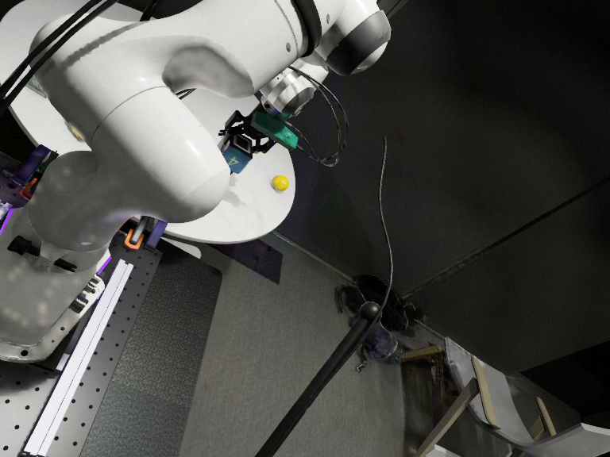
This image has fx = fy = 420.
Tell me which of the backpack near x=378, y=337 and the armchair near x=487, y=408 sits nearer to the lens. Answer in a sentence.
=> Of the armchair near x=487, y=408 and the backpack near x=378, y=337, the one nearer the lens is the armchair.
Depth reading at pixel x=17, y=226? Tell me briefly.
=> Pixel x=17, y=226 is at a depth of 53 centimeters.
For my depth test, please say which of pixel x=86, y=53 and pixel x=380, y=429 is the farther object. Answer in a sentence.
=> In this photo, of pixel x=86, y=53 and pixel x=380, y=429, the more distant one is pixel x=380, y=429.
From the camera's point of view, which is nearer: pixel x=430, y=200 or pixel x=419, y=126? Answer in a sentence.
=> Between pixel x=430, y=200 and pixel x=419, y=126, the one more in the foreground is pixel x=419, y=126.
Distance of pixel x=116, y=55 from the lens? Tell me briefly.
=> The camera's distance to pixel x=116, y=55 comes out to 41 centimeters.
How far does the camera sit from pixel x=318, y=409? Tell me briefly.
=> The camera's distance to pixel x=318, y=409 comes out to 207 centimeters.
